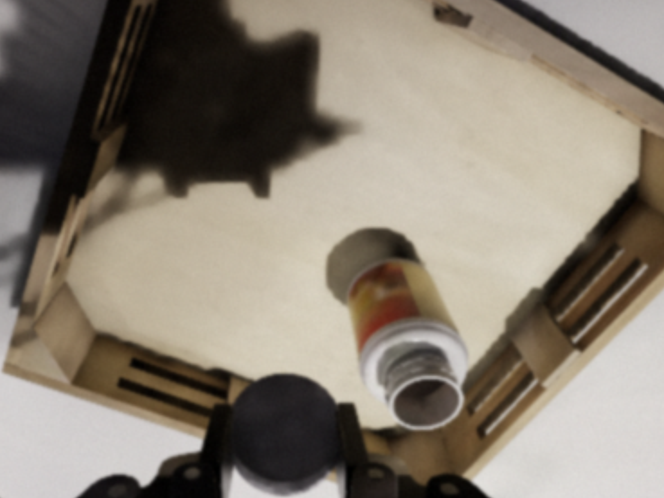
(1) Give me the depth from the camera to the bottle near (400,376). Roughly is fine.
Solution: 24 cm.
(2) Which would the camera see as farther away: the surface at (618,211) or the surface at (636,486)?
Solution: The surface at (636,486).
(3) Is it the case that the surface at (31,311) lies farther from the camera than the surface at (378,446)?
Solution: No.
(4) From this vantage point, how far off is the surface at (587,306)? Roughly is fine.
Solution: 31 cm.
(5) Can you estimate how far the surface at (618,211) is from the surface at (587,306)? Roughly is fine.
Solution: 6 cm.
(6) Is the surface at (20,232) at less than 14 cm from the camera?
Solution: No.
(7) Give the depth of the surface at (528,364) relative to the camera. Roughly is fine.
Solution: 32 cm.
